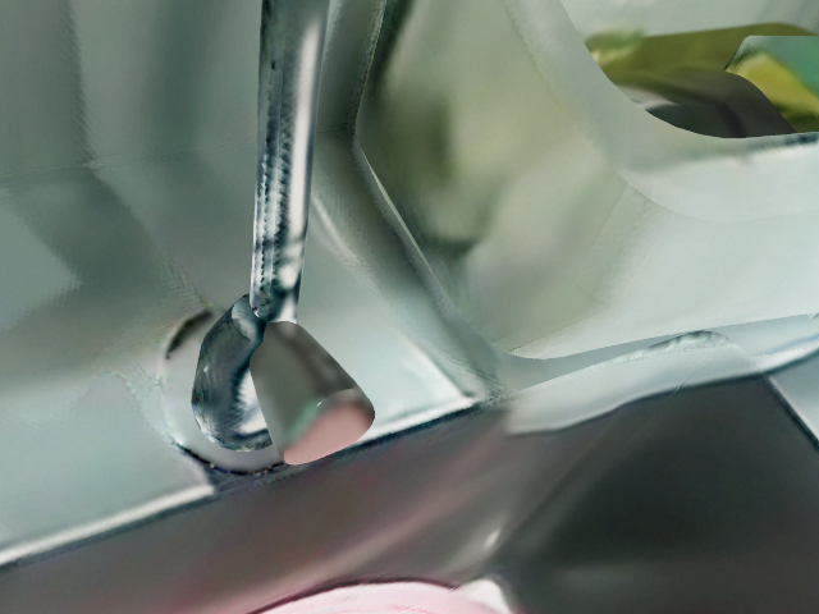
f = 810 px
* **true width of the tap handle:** 1.1 inches
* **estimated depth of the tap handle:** 9.0 inches
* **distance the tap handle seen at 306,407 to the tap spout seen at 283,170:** 2.6 inches
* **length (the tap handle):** 1.7 inches
